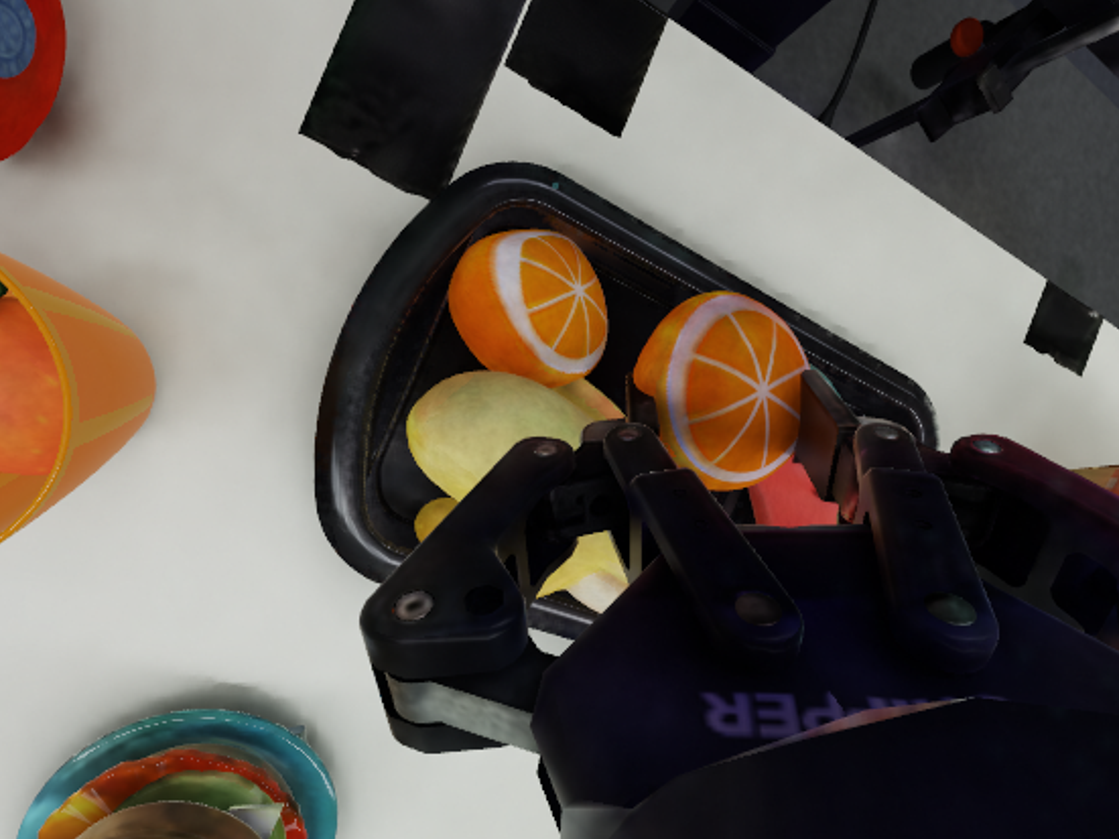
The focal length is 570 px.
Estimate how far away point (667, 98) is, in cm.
23.0
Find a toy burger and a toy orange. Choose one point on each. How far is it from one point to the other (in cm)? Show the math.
Toy burger: pixel (82, 815), depth ~ 18.1 cm
Toy orange: pixel (715, 415), depth ~ 14.6 cm
Offset across the image ~ 23.1 cm
Depth offset = 18.1 - 14.6 = 3.5 cm
Distance = sqrt(offset across the image**2 + depth offset**2) = sqrt(23.1**2 + 3.5**2) = 23.4 cm
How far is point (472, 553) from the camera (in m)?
0.093
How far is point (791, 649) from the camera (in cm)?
7.2
